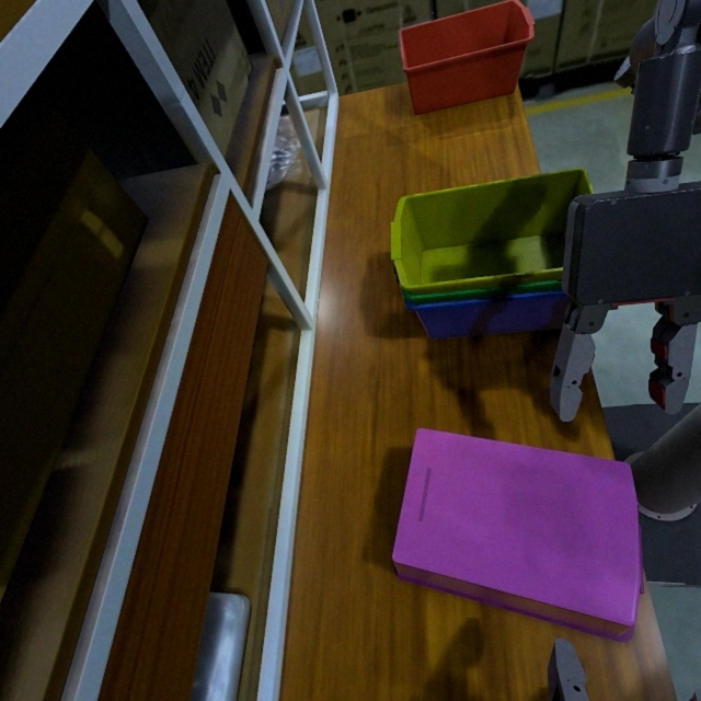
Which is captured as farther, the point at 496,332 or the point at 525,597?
the point at 496,332

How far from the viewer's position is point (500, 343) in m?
0.832

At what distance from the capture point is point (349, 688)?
621 mm

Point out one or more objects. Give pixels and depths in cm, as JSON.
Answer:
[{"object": "red plastic bin", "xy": [480, 59], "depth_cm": 110.8}, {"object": "magenta plastic bin", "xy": [588, 570], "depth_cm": 50.9}, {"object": "yellow-green plastic bin", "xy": [429, 251], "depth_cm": 90.8}, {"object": "green plastic bin", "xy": [542, 286], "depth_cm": 68.6}, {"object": "blue plastic bin", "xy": [526, 305], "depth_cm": 74.3}]

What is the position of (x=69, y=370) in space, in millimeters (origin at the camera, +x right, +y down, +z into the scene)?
(-266, 19, 410)

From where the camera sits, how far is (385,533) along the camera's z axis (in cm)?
71.2

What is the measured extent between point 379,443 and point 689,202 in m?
0.558

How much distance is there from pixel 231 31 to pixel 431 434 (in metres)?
0.782

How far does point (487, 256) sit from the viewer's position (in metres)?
0.866

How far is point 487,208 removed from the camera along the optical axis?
81.7 cm

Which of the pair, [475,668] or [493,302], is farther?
[493,302]

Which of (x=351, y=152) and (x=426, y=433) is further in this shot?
(x=351, y=152)

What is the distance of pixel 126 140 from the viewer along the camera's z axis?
64.4cm

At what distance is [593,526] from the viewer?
52.9 centimetres

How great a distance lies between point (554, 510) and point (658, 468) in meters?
0.670

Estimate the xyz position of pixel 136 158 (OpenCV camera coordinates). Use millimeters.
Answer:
(-332, -298, 670)

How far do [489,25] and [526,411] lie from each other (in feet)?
3.687

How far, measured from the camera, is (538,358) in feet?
2.621
